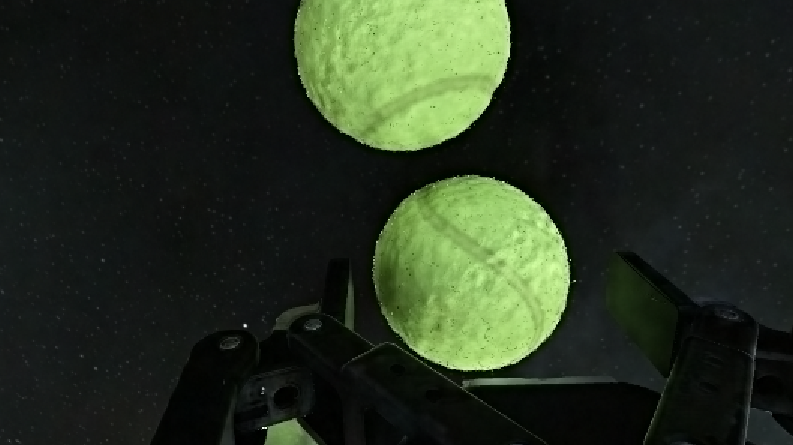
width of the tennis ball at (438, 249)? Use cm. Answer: 6.4 cm
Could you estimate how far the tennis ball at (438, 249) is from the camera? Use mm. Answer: 142 mm
